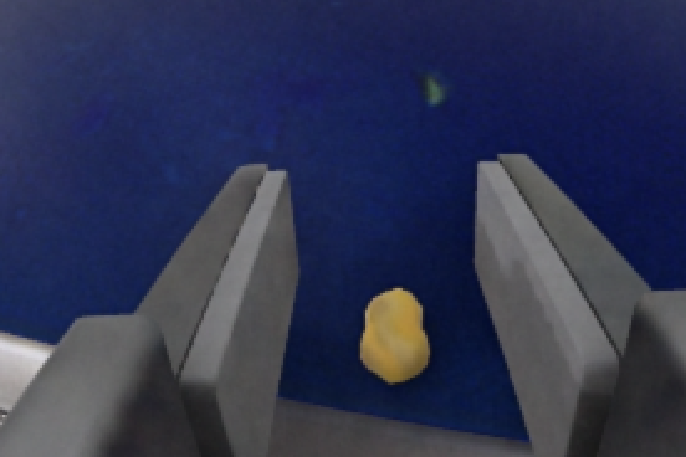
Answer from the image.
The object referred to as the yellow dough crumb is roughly 0.015 meters long.
